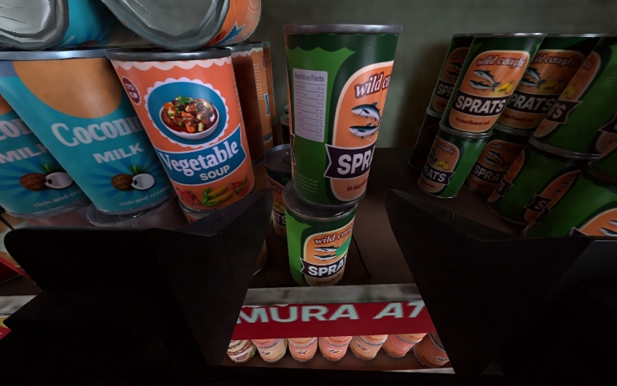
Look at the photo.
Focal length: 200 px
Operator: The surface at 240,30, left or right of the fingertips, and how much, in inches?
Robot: 2.0 inches to the left.
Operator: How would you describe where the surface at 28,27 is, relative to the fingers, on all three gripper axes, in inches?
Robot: 5.1 inches to the left; 3.0 inches up; 0.3 inches forward.
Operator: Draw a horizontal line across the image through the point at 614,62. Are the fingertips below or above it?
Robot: Below.
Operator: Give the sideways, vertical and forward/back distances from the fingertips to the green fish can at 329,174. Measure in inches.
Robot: 0.0 inches to the right; 0.4 inches up; 0.3 inches forward.
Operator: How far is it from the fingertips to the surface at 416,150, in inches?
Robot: 11.0 inches.
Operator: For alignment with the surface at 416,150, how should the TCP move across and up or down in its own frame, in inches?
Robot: 6.2 inches to the right; 1.5 inches down.
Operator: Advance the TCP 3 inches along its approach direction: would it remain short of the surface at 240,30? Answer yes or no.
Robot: No.
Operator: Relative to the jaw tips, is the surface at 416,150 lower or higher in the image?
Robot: Higher.
